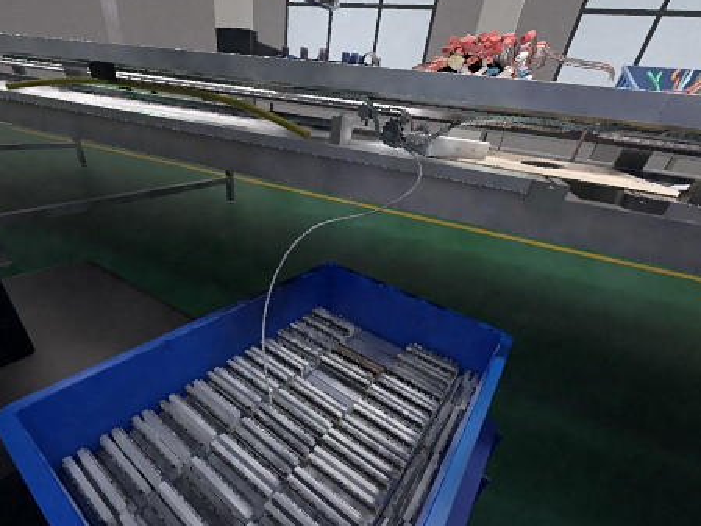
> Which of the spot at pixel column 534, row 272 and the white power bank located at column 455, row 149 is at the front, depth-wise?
the white power bank located at column 455, row 149
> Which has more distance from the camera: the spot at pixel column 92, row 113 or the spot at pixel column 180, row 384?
the spot at pixel column 92, row 113
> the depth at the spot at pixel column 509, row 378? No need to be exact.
1.02 m
